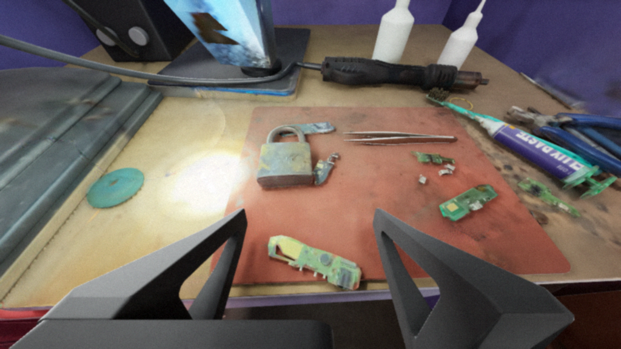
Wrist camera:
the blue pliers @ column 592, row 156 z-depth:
6.9 inches.
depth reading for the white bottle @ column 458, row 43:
10.2 inches.
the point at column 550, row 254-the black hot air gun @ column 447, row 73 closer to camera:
The point at column 550, row 254.
